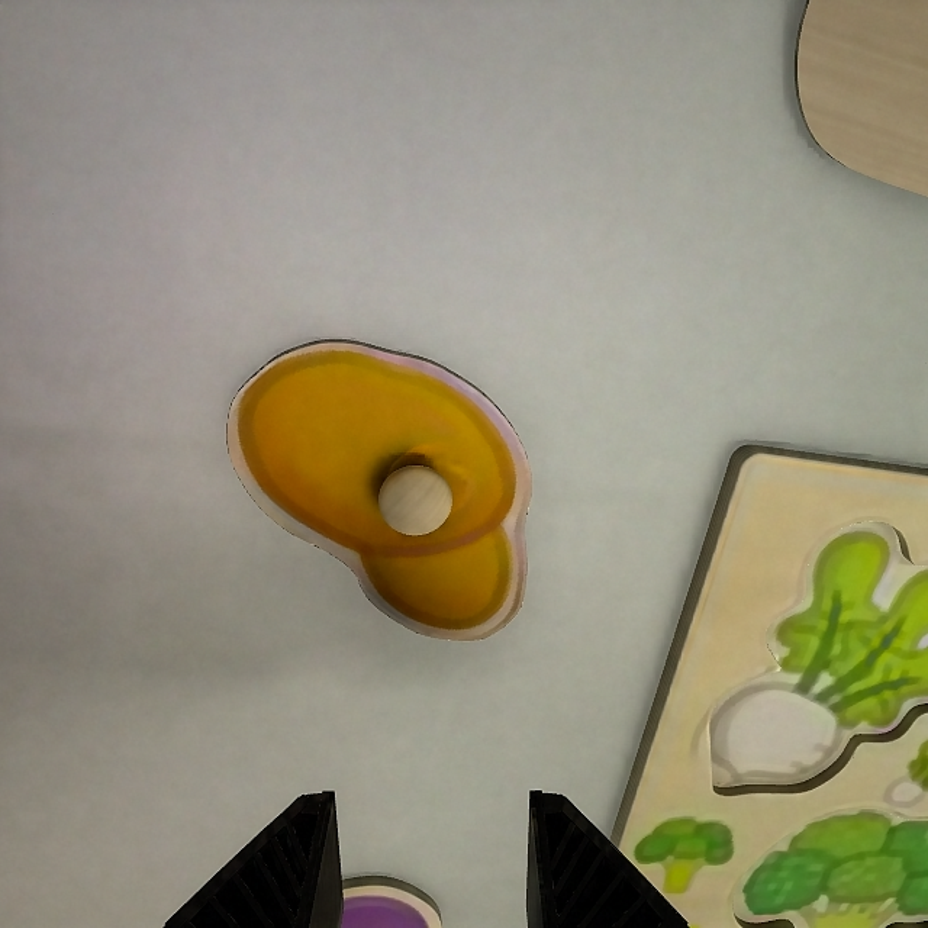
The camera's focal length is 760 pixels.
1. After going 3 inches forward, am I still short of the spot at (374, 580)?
no
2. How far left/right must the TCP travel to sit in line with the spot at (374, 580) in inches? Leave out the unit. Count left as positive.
+0.5
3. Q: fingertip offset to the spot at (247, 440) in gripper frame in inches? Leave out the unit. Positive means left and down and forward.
(+1.3, -1.9, +1.7)
